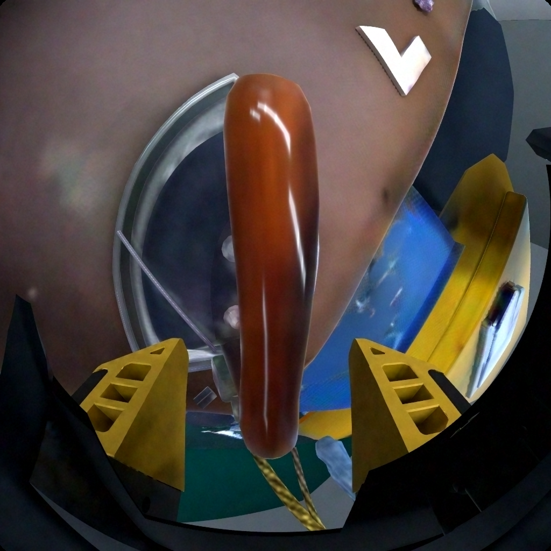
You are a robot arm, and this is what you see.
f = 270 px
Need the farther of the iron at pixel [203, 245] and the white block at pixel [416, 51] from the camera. Seen from the camera, of the iron at pixel [203, 245] and the white block at pixel [416, 51] the further one is the white block.
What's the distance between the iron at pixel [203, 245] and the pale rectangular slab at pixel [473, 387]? The distance from the iron at pixel [203, 245] to the pale rectangular slab at pixel [473, 387] is 80.4 centimetres.
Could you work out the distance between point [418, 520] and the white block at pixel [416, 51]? In the real scene, point [418, 520] and the white block at pixel [416, 51] are separated by 30.0 centimetres, point to point.
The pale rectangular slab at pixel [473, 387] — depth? From where the picture was taken, the pale rectangular slab at pixel [473, 387] is about 55.8 centimetres away.
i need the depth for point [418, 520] Looking through the camera, point [418, 520] is about 1.4 centimetres away.
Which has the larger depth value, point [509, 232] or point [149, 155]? Looking at point [509, 232] and point [149, 155], the one further back is point [509, 232].
